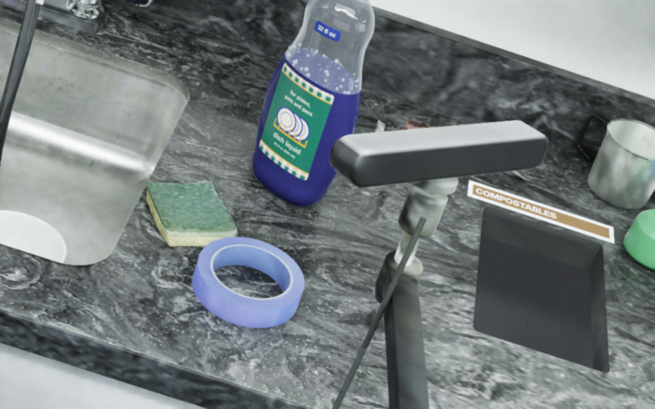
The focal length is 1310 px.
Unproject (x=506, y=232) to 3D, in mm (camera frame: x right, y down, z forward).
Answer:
(209, 33, 1523)

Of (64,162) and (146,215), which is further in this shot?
(64,162)

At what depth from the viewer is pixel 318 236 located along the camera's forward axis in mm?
1367

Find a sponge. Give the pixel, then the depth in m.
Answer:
[180,204], 1.317 m

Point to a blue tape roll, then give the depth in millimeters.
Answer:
[290, 280], 1255 millimeters

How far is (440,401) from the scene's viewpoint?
1.211 meters

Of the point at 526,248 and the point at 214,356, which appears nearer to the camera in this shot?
the point at 214,356

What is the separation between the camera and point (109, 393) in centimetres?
119.0

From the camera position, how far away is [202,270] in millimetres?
1226

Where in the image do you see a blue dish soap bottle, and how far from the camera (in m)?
(324, 50), 1.294 m

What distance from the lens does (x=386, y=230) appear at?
55.57 inches

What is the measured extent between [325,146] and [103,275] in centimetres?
27.3

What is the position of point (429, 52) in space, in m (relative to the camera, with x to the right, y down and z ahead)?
(0.126, -0.188, 1.611)

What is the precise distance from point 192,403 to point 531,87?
0.666 meters

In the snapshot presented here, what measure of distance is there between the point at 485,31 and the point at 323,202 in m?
0.341

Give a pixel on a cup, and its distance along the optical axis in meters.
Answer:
[632, 144], 1.628 meters

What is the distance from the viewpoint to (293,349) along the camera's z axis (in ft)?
3.976

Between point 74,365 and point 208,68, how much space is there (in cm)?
52.7

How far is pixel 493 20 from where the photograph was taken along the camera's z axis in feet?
5.228

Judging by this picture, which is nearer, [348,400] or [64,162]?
[348,400]

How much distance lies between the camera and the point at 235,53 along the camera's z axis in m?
1.632
